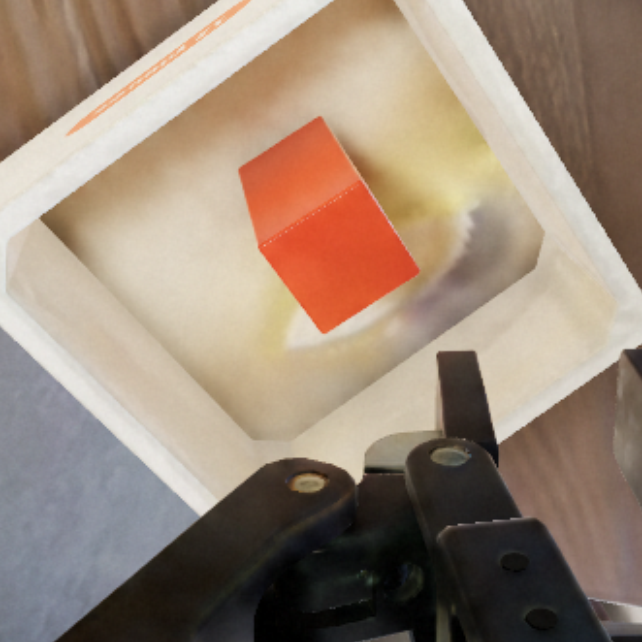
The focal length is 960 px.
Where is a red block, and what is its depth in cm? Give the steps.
Position in the image: (303, 233)
Edge pixels: (267, 260), (372, 192)
Size in the image = sqrt((372 - 267)**2 + (260 - 192)**2) = 125 px
True size ~ 2.9 cm
Depth = focal length * true size / size in the image = 960 * 2.9 / 125 = 22.3 cm
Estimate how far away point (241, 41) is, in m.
0.209
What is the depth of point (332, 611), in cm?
12.2
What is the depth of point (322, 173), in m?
0.235
